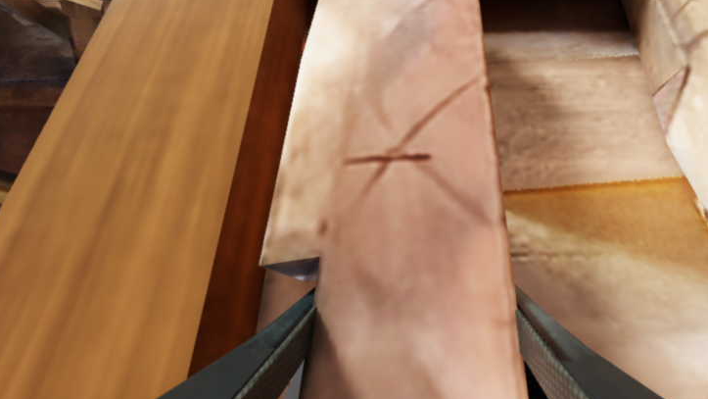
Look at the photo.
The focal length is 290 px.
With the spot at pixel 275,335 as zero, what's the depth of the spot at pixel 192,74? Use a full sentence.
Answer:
The difference in camera distance, the spot at pixel 192,74 minus the spot at pixel 275,335, is 0.080 m.
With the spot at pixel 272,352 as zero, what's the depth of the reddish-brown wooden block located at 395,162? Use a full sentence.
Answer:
The difference in camera distance, the reddish-brown wooden block located at 395,162 minus the spot at pixel 272,352, is 0.027 m.
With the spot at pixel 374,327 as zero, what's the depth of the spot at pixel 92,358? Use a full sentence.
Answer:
The difference in camera distance, the spot at pixel 92,358 minus the spot at pixel 374,327, is 0.037 m.
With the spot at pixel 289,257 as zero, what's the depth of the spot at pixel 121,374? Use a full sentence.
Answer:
The difference in camera distance, the spot at pixel 121,374 minus the spot at pixel 289,257, is 0.022 m.
